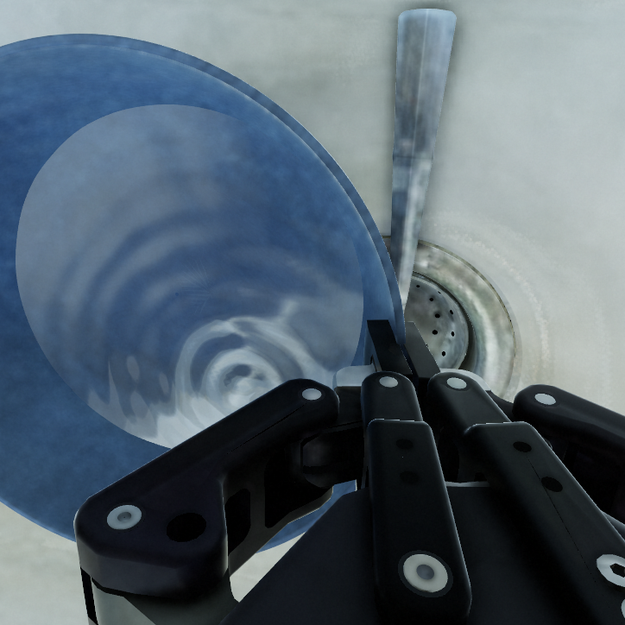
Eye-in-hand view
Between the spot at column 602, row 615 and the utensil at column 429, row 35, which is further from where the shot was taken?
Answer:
the utensil at column 429, row 35
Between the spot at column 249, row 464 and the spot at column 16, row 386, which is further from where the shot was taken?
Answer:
the spot at column 16, row 386
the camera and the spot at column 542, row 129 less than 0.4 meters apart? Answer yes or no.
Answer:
yes
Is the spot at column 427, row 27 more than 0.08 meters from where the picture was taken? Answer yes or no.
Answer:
yes
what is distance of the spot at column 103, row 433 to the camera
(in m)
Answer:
0.229 meters
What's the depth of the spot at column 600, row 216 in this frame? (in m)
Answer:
0.211 meters
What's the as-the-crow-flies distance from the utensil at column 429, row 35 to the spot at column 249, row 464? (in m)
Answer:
0.171 meters
